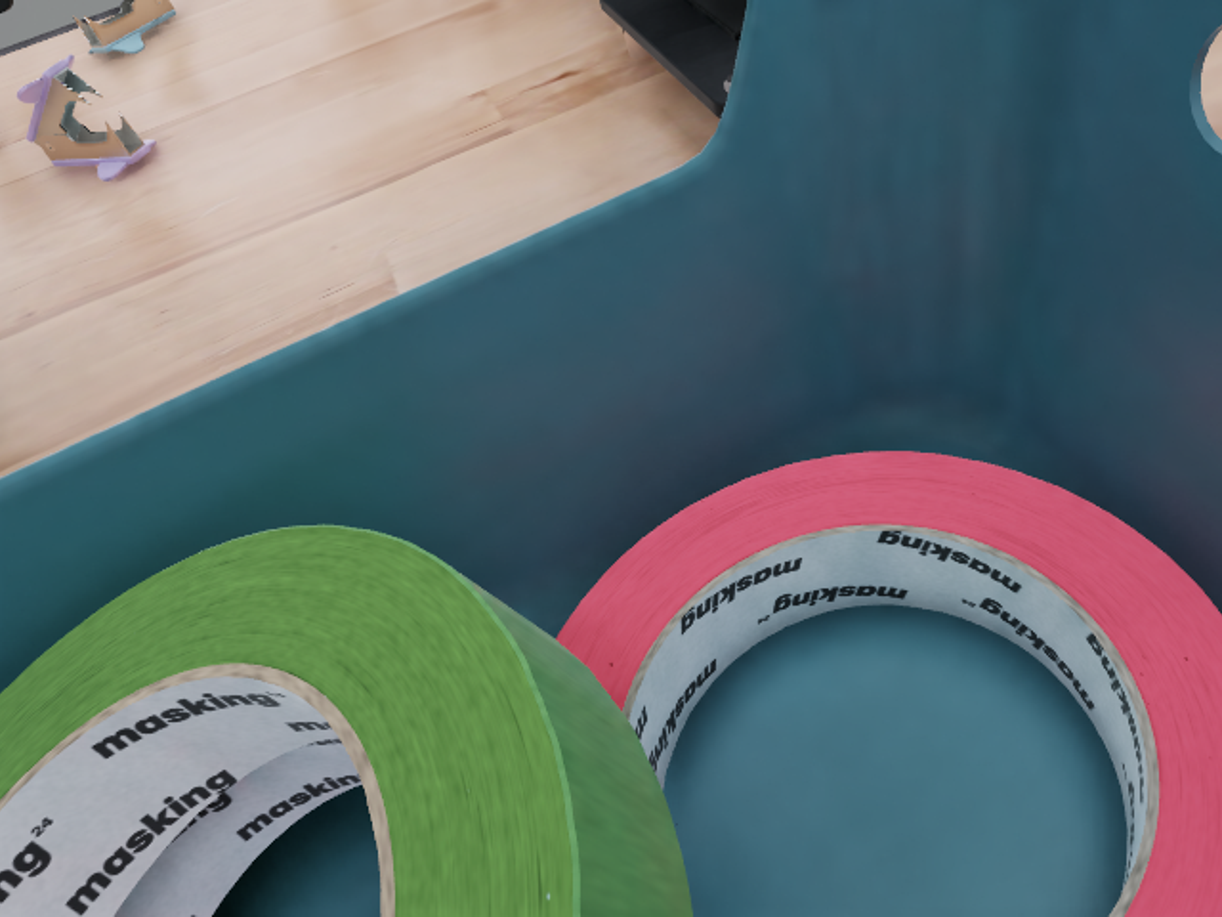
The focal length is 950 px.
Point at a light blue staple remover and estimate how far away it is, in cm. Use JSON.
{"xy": [132, 21], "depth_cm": 51.7}
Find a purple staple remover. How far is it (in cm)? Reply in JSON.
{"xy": [54, 88], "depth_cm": 38.9}
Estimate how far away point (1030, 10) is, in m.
0.158
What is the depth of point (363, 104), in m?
0.409
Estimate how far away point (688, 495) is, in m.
0.213
